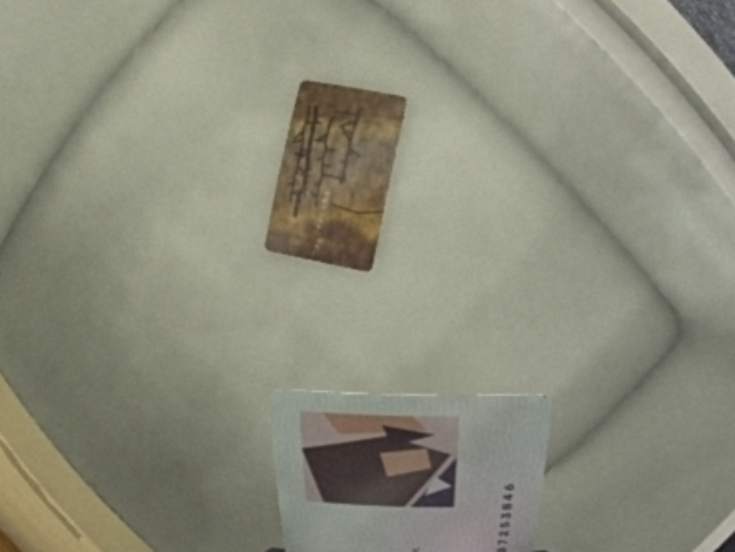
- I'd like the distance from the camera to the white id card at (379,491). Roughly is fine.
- Its depth is about 9 centimetres.
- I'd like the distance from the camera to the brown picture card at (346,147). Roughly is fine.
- Its depth is about 21 centimetres.
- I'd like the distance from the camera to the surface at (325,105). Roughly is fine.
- Its depth is about 21 centimetres.
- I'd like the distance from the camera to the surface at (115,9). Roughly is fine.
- Its depth is about 19 centimetres.
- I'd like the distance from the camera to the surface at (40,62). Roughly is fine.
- Its depth is about 17 centimetres.
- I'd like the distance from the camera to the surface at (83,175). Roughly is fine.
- Its depth is about 23 centimetres.
